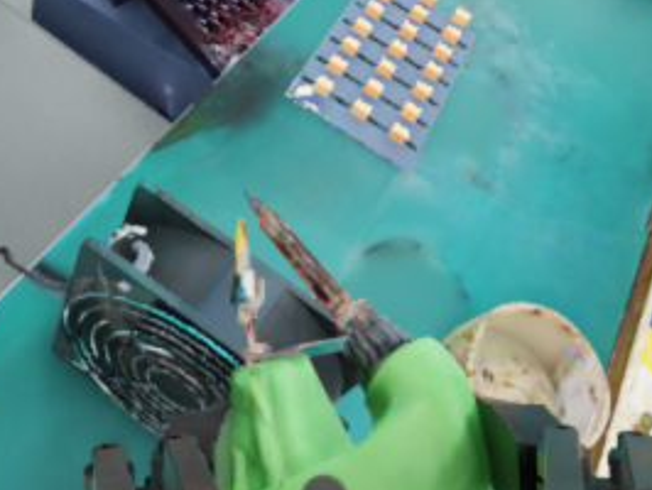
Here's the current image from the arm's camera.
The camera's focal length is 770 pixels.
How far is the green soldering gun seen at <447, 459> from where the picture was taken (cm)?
19.8 centimeters.
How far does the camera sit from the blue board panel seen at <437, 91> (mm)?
557 millimeters.
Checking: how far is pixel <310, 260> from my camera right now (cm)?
24.2 centimeters.
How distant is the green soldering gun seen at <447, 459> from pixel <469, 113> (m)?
0.400 meters.
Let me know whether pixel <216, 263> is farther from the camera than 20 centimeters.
Yes.
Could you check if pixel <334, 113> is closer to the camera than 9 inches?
No.
